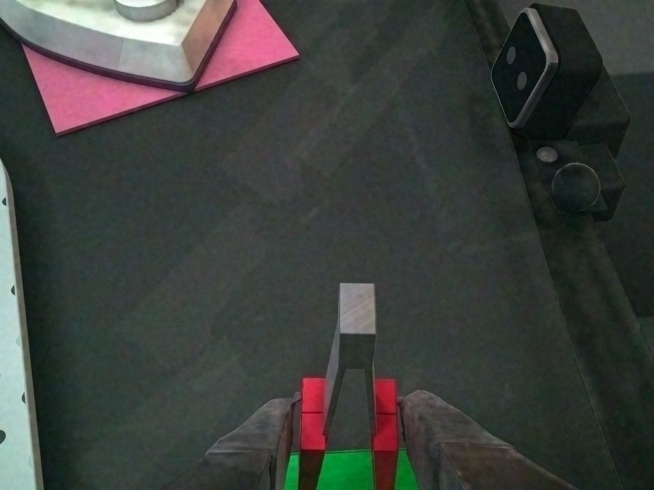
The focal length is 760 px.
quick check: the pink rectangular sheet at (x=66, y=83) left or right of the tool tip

Left.

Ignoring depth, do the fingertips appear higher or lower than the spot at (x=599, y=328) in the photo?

Lower.

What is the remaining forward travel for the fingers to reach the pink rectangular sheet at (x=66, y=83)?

0.257 m.

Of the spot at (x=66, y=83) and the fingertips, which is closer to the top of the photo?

The spot at (x=66, y=83).

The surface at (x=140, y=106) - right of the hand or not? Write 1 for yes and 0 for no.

0

